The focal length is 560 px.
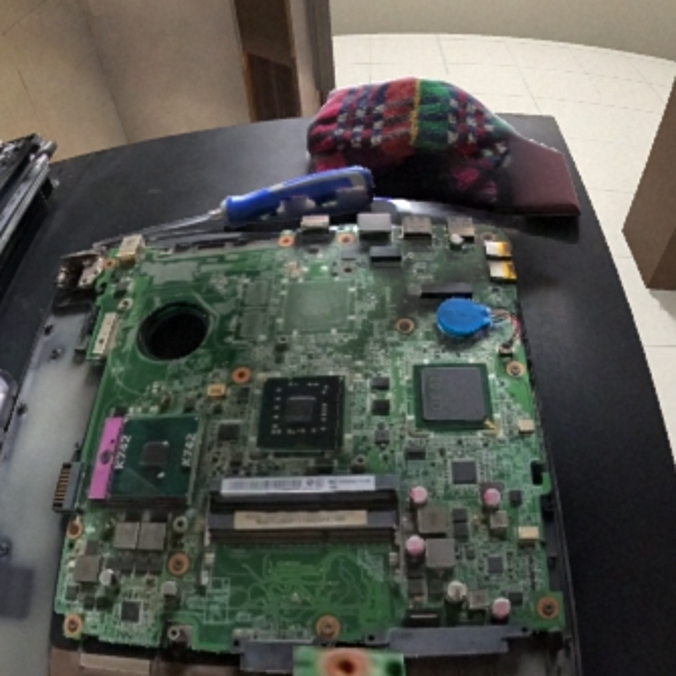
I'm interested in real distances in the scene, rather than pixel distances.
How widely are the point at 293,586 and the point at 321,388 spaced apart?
0.262 feet

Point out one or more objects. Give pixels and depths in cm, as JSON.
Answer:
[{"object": "green laptop motherboard", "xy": [420, 446], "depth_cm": 20.5}, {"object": "blue handled screwdriver", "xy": [293, 194], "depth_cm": 29.8}]

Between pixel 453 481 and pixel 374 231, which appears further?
pixel 374 231

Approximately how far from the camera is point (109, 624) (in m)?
0.170

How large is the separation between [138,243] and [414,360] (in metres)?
0.162

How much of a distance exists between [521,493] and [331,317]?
11.2 centimetres

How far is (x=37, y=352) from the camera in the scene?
0.270 m

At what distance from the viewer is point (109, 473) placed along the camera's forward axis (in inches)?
8.00

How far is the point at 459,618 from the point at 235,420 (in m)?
0.114

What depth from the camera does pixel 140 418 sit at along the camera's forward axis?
220 mm

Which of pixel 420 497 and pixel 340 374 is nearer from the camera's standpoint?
pixel 420 497

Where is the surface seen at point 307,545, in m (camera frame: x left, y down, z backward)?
(0.011, 0.071, -0.183)

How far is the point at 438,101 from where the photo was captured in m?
0.334

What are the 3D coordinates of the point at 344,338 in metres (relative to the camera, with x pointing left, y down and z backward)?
(-0.003, 0.000, -0.240)

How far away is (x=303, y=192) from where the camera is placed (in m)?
0.298

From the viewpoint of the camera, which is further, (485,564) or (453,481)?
(453,481)

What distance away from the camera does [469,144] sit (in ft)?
1.079

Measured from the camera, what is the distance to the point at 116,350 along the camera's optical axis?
9.82 inches
